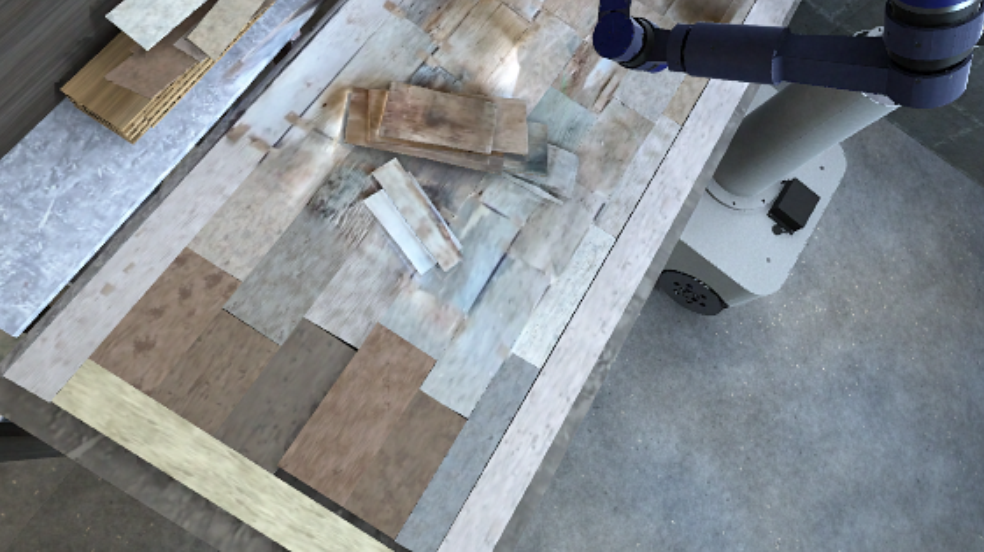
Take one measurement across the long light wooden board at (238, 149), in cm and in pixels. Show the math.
True span ≈ 6.4 cm
Opposite edges: (224, 136), (255, 165)
Span in pixels = √((255 − 224)² + (165 − 136)²) = 42 px
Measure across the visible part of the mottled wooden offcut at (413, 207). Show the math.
True span ≈ 19.4 cm
Opposite edges: (382, 164), (455, 264)
Span in pixels = √((455 − 382)² + (264 − 164)²) = 124 px
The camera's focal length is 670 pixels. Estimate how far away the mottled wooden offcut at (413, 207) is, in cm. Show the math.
Distance from the camera = focal length × true span / span in pixels = 670 × 19.4 / 124 = 104.8 cm
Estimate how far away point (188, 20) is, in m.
0.891
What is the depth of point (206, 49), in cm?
86.4
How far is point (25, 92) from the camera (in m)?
0.839
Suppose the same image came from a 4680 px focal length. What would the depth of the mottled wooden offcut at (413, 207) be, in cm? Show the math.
Distance from the camera = focal length × true span / span in pixels = 4680 × 19.4 / 124 = 732.2 cm
